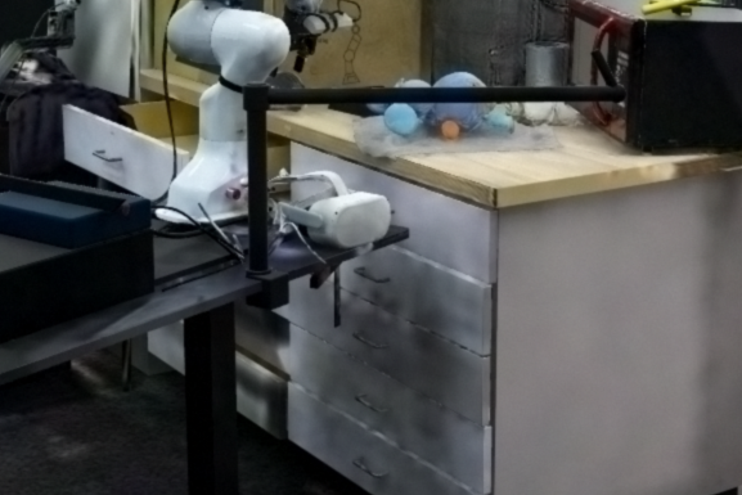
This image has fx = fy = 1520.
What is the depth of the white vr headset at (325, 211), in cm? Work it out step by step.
True span ≈ 13.9 cm
Edges: (317, 242), (336, 174)
Span in pixels = √((336 - 317)² + (242 - 174)²) = 71 px
Distance from the camera = focal length · true span / span in pixels = 1520 · 13.9 / 71 = 297.6 cm
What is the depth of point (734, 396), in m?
3.349
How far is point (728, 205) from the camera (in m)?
3.237
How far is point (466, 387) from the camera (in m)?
2.956
